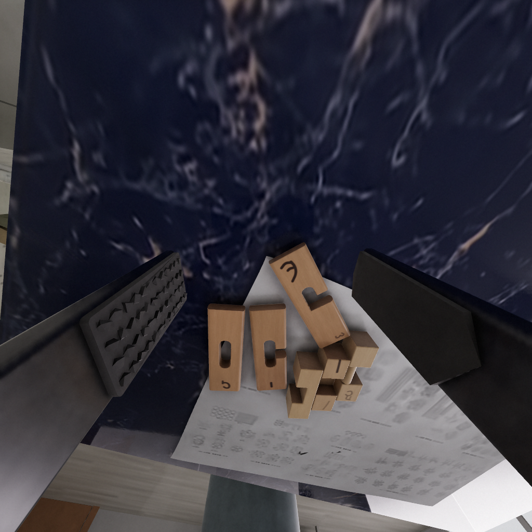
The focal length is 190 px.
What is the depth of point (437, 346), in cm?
5.0
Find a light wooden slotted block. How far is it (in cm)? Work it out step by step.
Location: (230, 329)
Endpoints: (208, 347), (242, 347)
Size in the image = 242 − 208 = 34 px
Physical size ≈ 2.8 cm
Distance = focal length × physical size ÷ size in the image = 190 × 2.8 ÷ 34 = 15.6 cm
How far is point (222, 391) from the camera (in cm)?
19.3
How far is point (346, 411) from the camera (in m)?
0.211
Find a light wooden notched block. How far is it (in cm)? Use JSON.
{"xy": [321, 319], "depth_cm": 15.2}
